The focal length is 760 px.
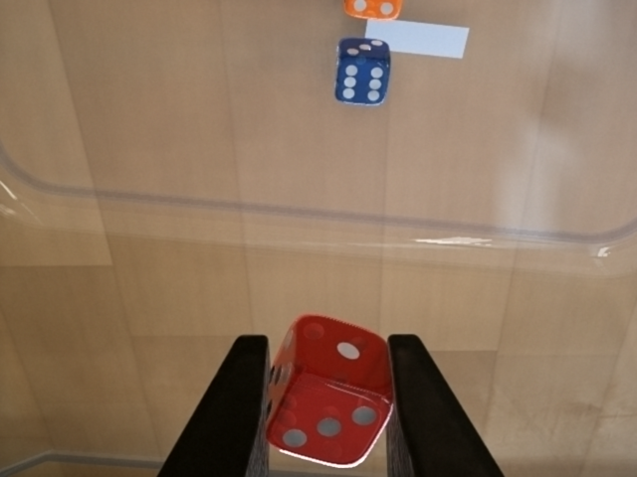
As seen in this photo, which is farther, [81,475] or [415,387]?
[81,475]

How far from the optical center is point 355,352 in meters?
0.098

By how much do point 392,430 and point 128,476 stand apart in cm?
28.5

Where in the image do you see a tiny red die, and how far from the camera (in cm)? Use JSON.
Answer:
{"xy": [336, 368], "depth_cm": 9.4}

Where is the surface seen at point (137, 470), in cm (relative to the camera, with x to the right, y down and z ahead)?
(-8.2, 10.6, 34.7)

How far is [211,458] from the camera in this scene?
84 mm

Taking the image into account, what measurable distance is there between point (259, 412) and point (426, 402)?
0.020 m

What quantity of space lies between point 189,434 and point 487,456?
0.109 feet

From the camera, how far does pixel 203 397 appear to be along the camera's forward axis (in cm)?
9.2

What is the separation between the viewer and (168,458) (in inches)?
3.31

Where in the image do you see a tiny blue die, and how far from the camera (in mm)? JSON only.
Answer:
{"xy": [352, 59], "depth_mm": 196}

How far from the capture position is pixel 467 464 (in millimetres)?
83

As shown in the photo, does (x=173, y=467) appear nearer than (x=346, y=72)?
Yes

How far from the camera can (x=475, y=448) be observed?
85mm

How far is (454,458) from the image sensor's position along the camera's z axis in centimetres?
8.4

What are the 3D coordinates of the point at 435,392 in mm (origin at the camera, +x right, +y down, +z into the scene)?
(14, 19, 92)

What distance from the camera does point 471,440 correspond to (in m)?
0.086

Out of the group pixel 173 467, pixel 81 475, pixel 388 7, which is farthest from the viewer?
pixel 81 475
